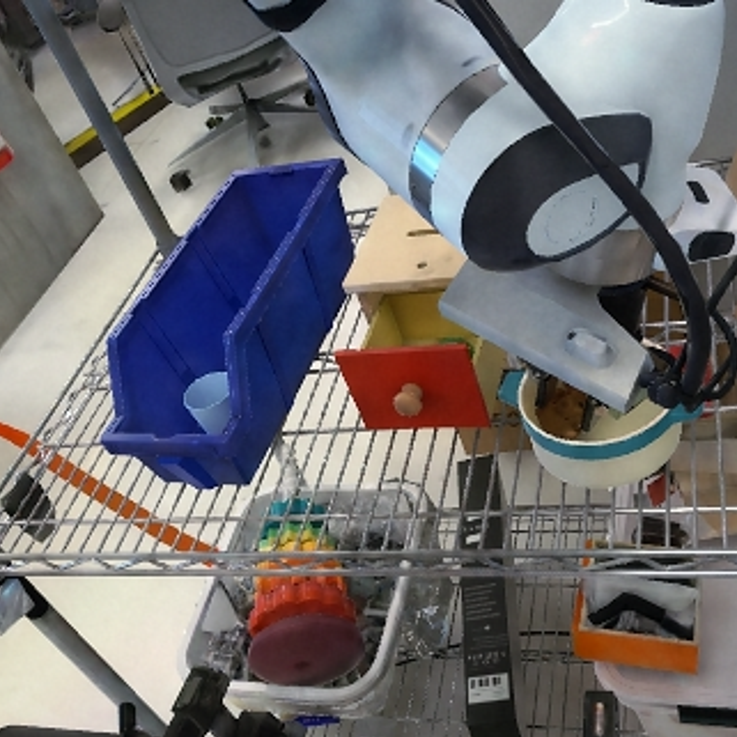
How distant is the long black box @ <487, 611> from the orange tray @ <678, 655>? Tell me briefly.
It's about 29.2 cm.
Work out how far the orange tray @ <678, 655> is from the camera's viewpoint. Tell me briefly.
That's 98.1 cm.
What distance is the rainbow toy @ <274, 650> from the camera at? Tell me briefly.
111.7 cm, roughly.
